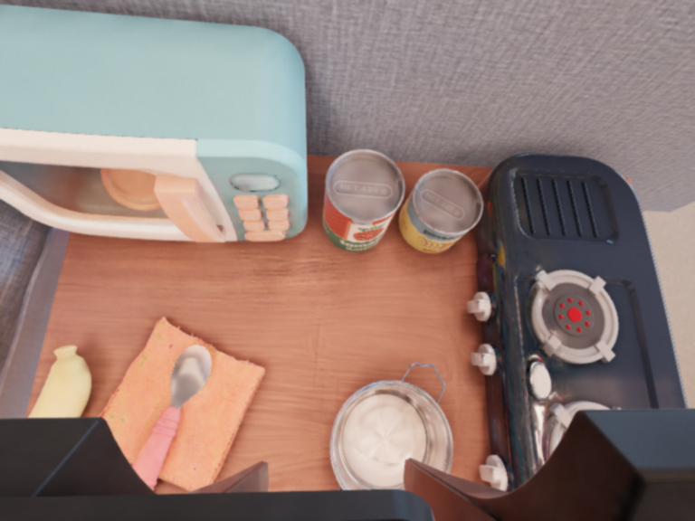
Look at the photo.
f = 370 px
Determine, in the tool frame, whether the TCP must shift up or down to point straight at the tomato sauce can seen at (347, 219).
In the gripper frame, pointing straight at the tomato sauce can seen at (347, 219) requires the gripper to move up.
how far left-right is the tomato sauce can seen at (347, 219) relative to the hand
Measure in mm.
The left-right offset of the tomato sauce can seen at (347, 219) with respect to the end effector is 11 millimetres right.
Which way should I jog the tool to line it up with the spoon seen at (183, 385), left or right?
To grasp the spoon, the jaws have to slide left.
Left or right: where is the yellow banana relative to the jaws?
Measured against the claw, the yellow banana lies left.
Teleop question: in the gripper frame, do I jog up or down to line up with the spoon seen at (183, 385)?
To aim directly at the spoon seen at (183, 385), the end effector must shift, in its own frame, down.
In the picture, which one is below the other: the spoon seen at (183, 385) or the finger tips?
In the picture, the finger tips are below the spoon seen at (183, 385).
